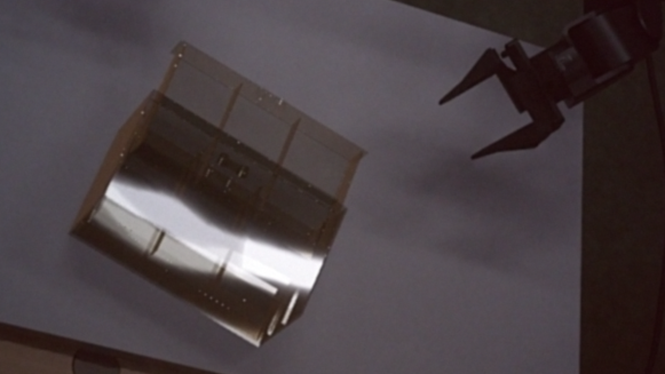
(1) need distance the smoky clear storage box near x=215, y=140 to the spot at x=60, y=270
Use feet. Digits only.
Solution: 0.7
(2) need distance the spot at x=319, y=277 to the spot at x=76, y=287
Use feet. Digits only.
Solution: 0.9
(3) need distance the spot at x=39, y=110 to the spot at x=85, y=134
Use feet. Digits only.
Solution: 0.2
(4) need distance the spot at x=117, y=6 to the spot at x=66, y=183
Use feet. Digits only.
Solution: 0.7
(5) Please report the distance between the lens and the smoky clear storage box near x=215, y=140. Use feet. Digits only.
Solution: 7.9
(6) How far from the camera would you say the spot at x=60, y=270 is in feet? Digits only.
Solution: 7.9
